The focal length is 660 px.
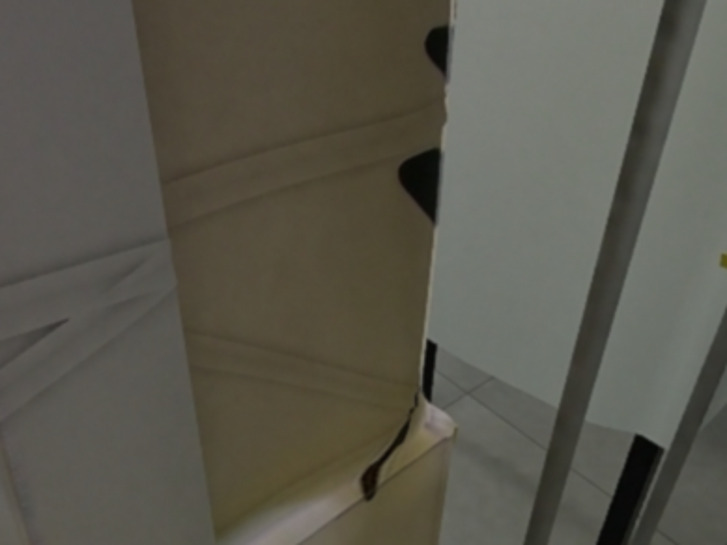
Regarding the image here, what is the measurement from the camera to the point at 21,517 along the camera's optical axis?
0.317 metres

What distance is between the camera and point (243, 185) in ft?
1.222

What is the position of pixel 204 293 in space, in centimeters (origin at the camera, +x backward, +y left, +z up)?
(-38.7, 9.6, -1.3)

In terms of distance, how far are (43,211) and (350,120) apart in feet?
0.662

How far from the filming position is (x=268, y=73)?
35.2 centimetres

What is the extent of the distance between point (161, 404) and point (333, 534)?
0.300 meters

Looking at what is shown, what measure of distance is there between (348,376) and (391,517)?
208 mm

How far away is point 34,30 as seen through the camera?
0.219 meters

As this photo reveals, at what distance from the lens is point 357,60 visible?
38.1cm

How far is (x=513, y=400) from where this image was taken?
1.745 metres

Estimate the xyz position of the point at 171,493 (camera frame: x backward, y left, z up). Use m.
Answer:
(-0.373, 0.113, -0.129)

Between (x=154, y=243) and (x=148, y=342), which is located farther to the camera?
(x=148, y=342)

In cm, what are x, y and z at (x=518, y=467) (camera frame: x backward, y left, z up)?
(-156.5, -34.3, -44.3)

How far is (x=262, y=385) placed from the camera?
45.8 centimetres

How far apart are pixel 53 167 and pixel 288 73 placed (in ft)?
0.511

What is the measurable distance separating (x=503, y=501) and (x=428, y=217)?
3.764ft

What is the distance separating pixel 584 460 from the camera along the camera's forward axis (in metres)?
1.595

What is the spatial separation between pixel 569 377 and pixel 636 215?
0.161 metres

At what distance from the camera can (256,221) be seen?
39.2 cm
